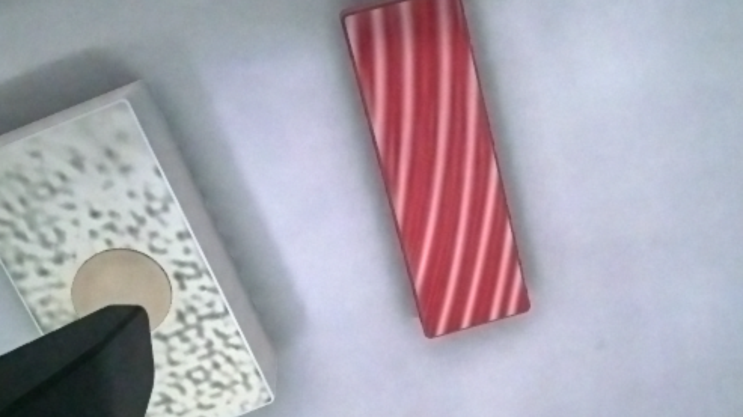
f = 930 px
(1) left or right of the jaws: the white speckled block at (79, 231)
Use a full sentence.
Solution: In the photo, the white speckled block at (79, 231) is found to the left of the gripper.
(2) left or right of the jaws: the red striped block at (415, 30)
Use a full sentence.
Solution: In the photo, the red striped block at (415, 30) is found to the left of the gripper.
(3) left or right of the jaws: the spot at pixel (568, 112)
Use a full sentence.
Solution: In the photo, the spot at pixel (568, 112) is found to the right of the gripper.
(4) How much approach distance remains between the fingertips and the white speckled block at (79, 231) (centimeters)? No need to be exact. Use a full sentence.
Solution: In the pointing direction, the distance still to close between the jaws and the white speckled block at (79, 231) is 7 cm.
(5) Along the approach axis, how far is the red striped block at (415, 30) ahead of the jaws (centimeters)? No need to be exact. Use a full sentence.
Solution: Along the tool axis, the red striped block at (415, 30) sits beyond the tool tip by 9 cm.
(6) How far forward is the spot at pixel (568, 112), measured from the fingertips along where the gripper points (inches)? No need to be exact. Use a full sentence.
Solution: Moving straight along its axis, the tool tip reaches the level of the spot at pixel (568, 112) after 4 in.
